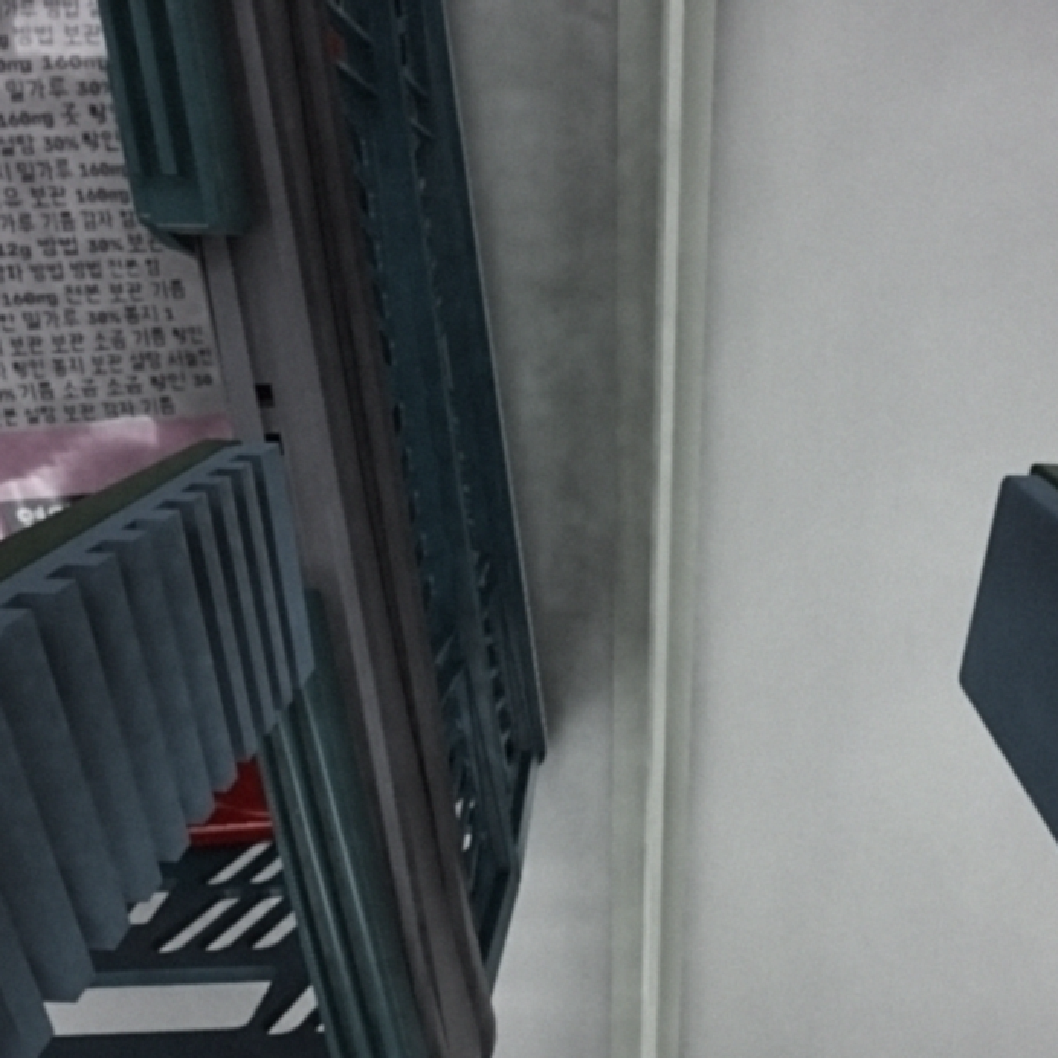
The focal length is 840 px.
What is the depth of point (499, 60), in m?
0.247
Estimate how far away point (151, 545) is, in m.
0.058
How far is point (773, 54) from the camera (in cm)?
24.9
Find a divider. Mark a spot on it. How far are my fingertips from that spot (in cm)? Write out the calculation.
Where the fingertips would meet: at (633, 572), depth ≈ 8.2 cm
Divider: at (666, 564), depth ≈ 24.4 cm
Ahead = object depth - fingertip depth = 24.4 - 8.2 = 16.2 cm
Right of the fingertips ≈ 0.8 cm
Down from the fingertips ≈ -0.5 cm
Total distance = √(ahead² + right² + down²) = √(16.2² + 0.8² + (-0.5)²) = 16.2 cm
